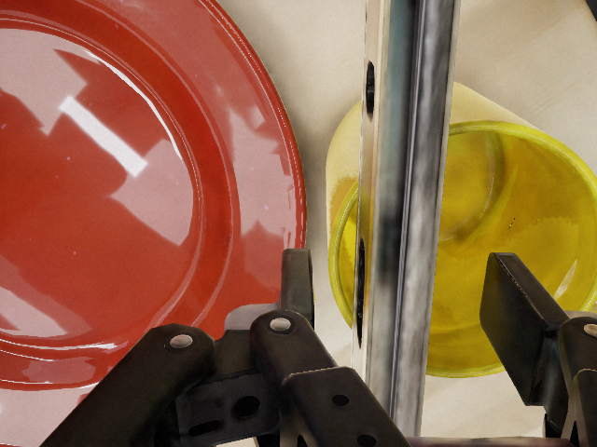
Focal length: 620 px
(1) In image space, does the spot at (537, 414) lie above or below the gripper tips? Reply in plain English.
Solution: The spot at (537, 414) appears below the gripper tips in the frame.
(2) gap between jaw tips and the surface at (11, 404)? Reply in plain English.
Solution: From the fingertips, the distance to the surface at (11, 404) comes to 23.7 centimetres.
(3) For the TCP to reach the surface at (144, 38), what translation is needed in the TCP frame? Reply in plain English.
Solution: My fingers reach the surface at (144, 38) once I move 8.6 centimetres left, 5.2 centimetres up and 10.8 centimetres forward.
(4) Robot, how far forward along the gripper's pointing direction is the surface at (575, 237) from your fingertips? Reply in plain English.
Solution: Along where the gripper points, the separation between its tips and the surface at (575, 237) is 3.6 centimetres.
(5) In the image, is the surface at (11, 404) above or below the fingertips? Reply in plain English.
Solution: The surface at (11, 404) appears below the fingertips in the image.
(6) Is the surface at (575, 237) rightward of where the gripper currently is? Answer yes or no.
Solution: yes
